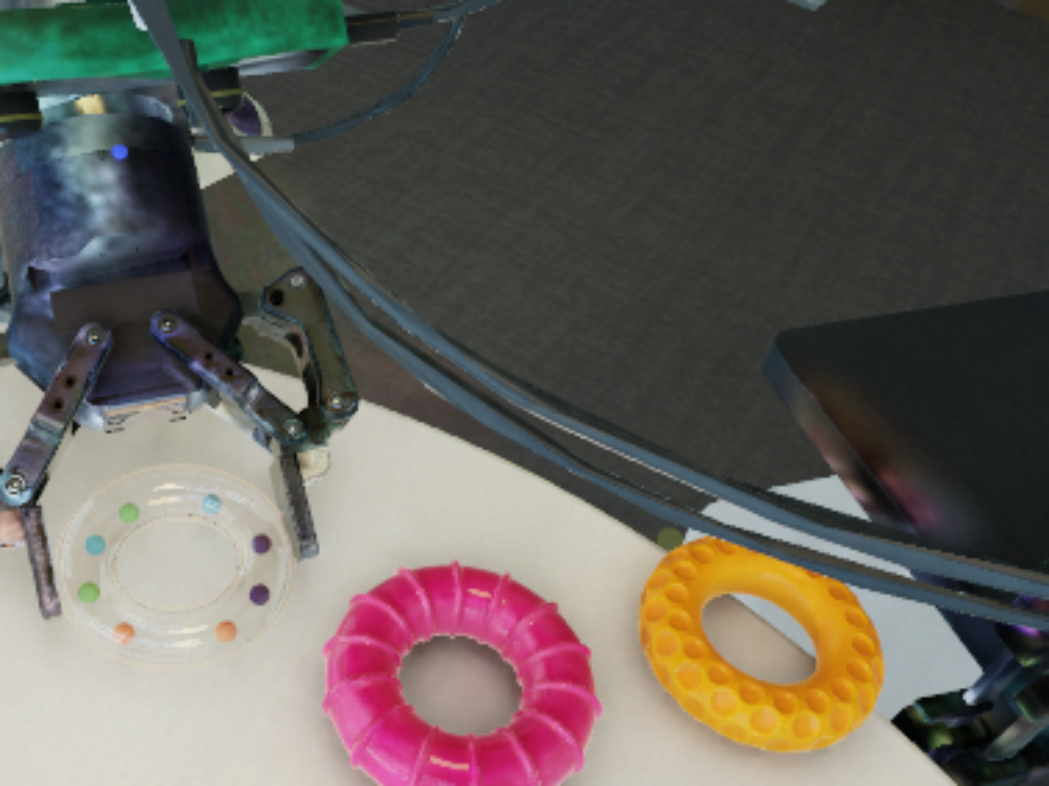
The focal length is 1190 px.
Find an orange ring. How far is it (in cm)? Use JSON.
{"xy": [717, 562], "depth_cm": 44.7}
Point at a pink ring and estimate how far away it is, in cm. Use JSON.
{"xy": [548, 717], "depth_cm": 38.6}
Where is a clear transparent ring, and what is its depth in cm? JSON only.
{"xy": [95, 587], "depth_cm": 39.5}
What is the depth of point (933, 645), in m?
1.224
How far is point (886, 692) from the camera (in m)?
1.176
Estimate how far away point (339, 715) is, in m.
0.388
